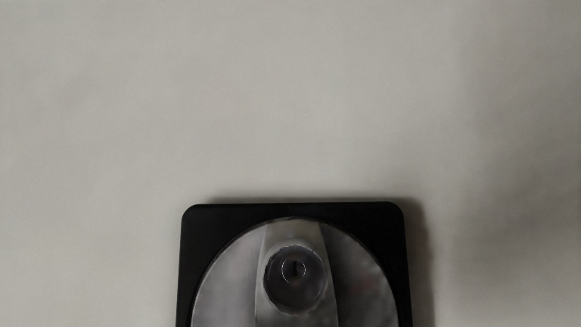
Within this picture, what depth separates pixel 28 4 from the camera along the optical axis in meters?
0.107

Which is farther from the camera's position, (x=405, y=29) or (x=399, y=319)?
(x=405, y=29)

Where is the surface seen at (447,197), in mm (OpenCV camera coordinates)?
(65, 14, 98)

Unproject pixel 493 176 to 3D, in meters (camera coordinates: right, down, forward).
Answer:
(0.086, 0.006, 0.100)

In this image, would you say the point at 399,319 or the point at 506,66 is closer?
the point at 399,319

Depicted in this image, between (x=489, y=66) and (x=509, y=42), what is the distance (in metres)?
0.017

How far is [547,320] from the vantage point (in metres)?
0.091

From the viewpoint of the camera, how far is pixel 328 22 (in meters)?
0.109

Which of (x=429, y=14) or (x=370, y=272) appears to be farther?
(x=429, y=14)

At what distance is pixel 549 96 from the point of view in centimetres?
10.6

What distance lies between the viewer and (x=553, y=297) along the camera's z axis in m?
0.093

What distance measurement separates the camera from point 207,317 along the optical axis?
0.279 ft

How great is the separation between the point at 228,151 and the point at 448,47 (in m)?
0.111

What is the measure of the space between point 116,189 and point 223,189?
0.141ft

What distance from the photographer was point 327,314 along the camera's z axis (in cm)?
7.5

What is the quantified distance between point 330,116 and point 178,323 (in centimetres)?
9.8

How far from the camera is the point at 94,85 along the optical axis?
4.01 inches

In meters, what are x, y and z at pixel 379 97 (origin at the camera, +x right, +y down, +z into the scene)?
(0.039, -0.029, 0.104)

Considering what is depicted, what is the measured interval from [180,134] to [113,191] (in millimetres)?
35

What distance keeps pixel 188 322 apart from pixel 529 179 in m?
0.147

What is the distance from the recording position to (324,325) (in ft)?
0.243
